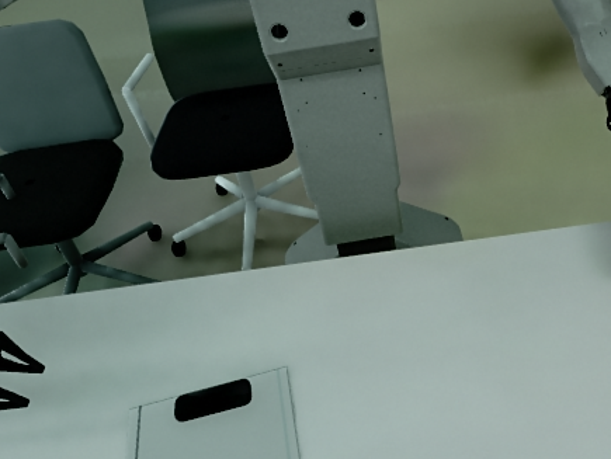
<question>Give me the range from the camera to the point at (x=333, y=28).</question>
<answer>Approximately 1021mm</answer>
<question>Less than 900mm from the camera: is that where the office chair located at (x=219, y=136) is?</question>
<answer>No</answer>
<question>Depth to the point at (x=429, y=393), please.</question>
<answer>Approximately 969mm</answer>
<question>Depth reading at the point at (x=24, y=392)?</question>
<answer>Approximately 1150mm</answer>
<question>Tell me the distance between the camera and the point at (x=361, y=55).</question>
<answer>Approximately 1083mm</answer>
